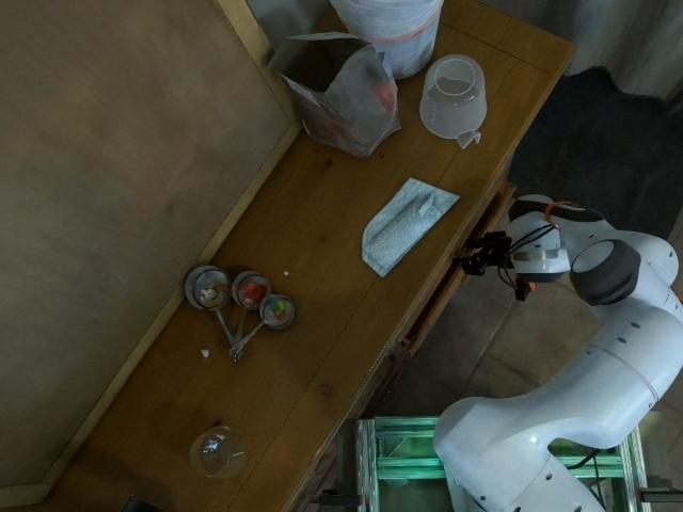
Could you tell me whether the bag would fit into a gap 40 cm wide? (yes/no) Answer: Yes.
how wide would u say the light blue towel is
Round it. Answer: About 9 cm.
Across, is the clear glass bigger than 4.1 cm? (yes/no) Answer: Yes.
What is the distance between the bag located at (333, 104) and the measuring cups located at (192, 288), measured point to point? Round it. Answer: About 46 cm.
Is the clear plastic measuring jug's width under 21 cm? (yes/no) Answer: Yes.
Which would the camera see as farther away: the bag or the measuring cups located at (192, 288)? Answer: The measuring cups.
